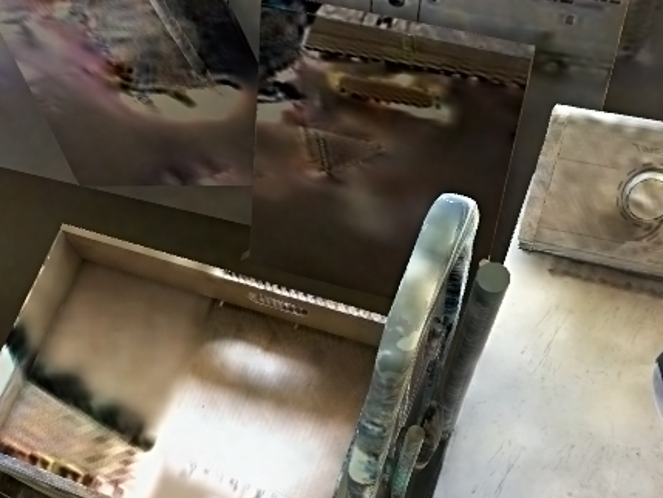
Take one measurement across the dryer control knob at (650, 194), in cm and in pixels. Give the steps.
Real size ~ 6.0 cm
Opposite edges: (650, 172), (650, 222)
Size in the image = 222 - 172 = 50 px
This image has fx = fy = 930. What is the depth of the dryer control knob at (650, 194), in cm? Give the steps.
Distance = focal length * real size / size in the image = 930 * 6.0 / 50 = 111.6 cm
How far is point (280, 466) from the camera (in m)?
1.234
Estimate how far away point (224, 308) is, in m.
1.332
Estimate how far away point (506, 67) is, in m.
1.401
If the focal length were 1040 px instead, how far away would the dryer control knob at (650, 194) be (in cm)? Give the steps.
Distance = focal length * real size / size in the image = 1040 * 6.0 / 50 = 124.8 cm
